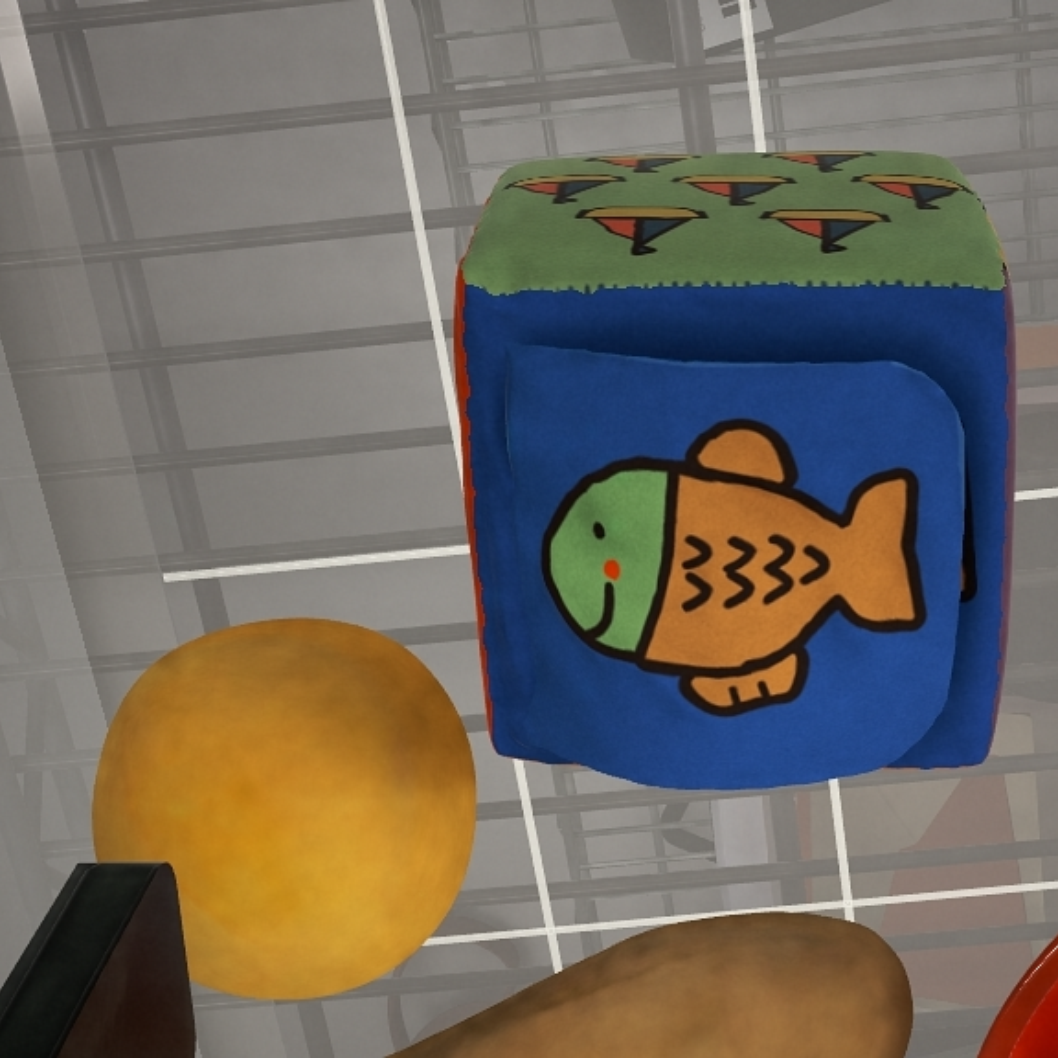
The real-world width of the colourful toy cube is close to 0.078 m.
Measured from the camera, the farther of the yellow ball and the colourful toy cube is the yellow ball.
